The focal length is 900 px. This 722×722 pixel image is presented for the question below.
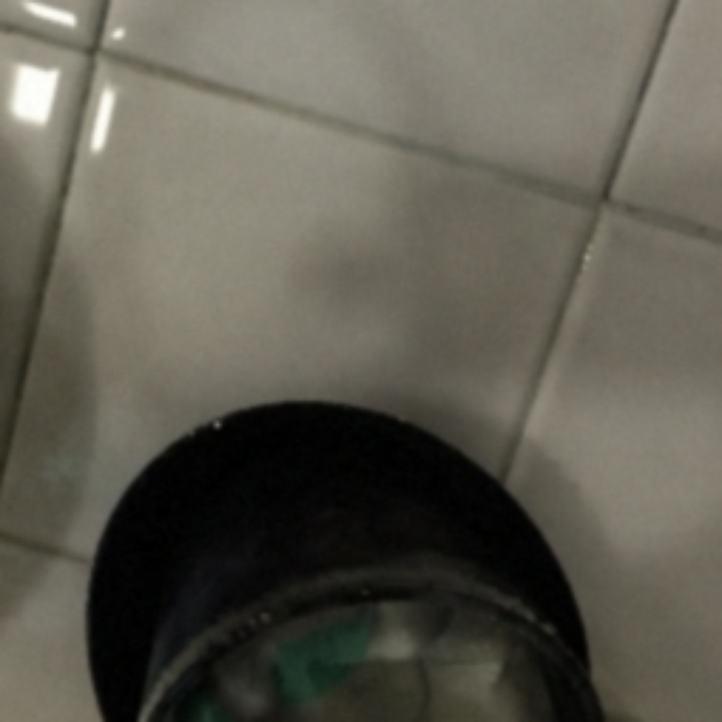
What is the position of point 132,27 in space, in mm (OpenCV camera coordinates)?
(-48, -69, 190)

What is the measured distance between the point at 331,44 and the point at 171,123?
1.47 inches

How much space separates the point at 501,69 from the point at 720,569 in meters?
0.121

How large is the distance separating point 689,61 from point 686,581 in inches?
4.45

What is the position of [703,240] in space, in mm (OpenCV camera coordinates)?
(72, -25, 197)

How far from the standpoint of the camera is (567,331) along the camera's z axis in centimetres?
20.0

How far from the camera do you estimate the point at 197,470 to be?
18.3 centimetres

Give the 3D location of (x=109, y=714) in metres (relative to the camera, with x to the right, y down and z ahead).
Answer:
(-0.047, 0.066, 0.163)

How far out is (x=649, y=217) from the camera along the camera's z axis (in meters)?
0.196

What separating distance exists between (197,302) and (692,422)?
0.368 ft

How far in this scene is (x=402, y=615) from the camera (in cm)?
14.6

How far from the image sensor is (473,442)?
20.4 centimetres

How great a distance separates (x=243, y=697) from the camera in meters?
0.144

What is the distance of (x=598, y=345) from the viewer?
0.200 metres

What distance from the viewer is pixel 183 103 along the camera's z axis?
0.193 metres

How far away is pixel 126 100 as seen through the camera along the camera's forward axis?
0.632ft
